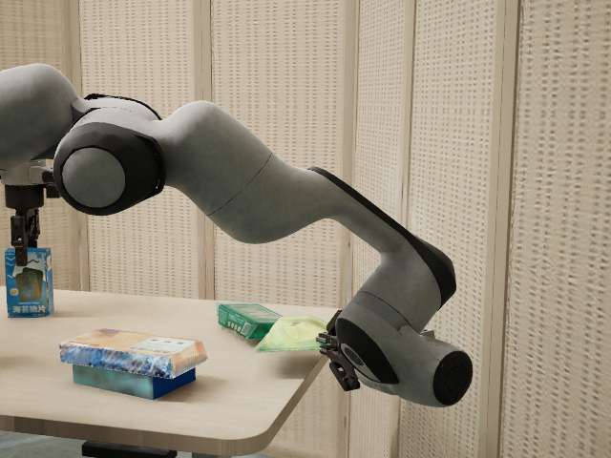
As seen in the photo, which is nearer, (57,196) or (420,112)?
(57,196)

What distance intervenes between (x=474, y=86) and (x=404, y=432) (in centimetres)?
84.6

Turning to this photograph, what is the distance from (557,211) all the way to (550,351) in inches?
8.82

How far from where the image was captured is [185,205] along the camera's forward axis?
103.43 inches

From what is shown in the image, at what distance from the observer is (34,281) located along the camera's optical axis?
5.401ft

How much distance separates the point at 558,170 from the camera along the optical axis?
4.064ft

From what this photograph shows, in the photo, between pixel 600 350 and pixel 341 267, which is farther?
pixel 341 267

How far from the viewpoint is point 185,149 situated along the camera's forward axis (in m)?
0.906

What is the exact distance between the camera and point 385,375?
1008mm

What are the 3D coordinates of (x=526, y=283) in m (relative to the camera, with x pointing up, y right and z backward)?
(-0.090, 0.362, -1.323)

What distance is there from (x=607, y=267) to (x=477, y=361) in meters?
0.385

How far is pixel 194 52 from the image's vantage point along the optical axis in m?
2.530

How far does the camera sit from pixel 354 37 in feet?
7.469

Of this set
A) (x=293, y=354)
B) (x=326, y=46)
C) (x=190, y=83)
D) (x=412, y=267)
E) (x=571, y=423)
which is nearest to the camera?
(x=412, y=267)

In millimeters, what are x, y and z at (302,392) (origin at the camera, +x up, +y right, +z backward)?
(-261, -5, -1286)

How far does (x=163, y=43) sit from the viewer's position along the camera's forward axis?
2.574 meters

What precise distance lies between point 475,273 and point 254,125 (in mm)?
1172

